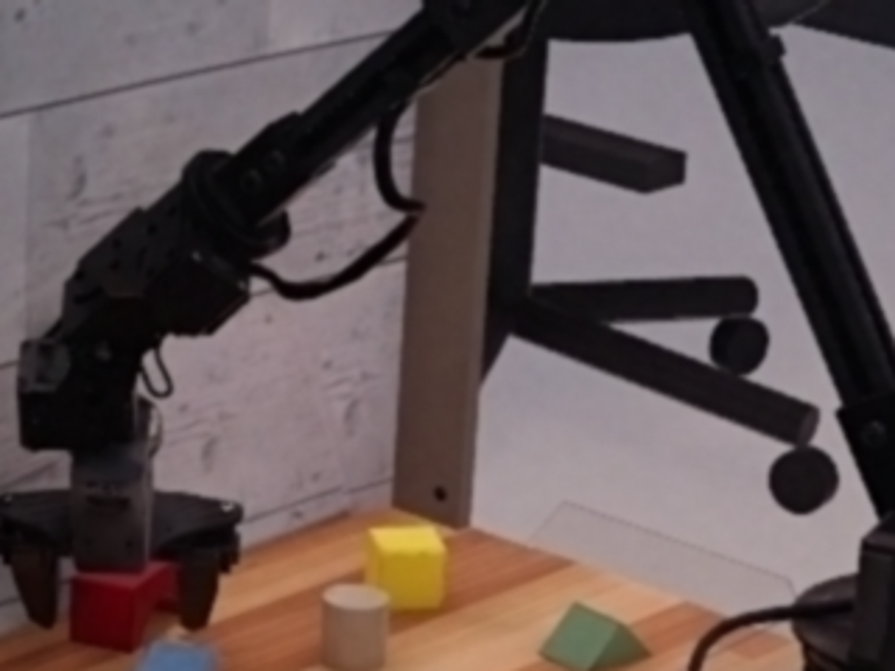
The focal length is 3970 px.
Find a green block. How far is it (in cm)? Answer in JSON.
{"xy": [602, 636], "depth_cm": 166.9}
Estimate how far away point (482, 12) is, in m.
1.400
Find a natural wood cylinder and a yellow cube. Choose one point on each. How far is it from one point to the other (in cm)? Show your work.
Natural wood cylinder: at (345, 633), depth ≈ 164.3 cm
Yellow cube: at (398, 568), depth ≈ 170.6 cm
Gap across the image ≈ 3.4 cm
Depth gap = 170.6 − 164.3 = 6.3 cm
Distance = √(gap across the image² + depth gap²) = √(3.4² + 6.3²) = 7.2 cm
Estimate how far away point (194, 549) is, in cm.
160.8
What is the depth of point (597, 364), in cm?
345.9
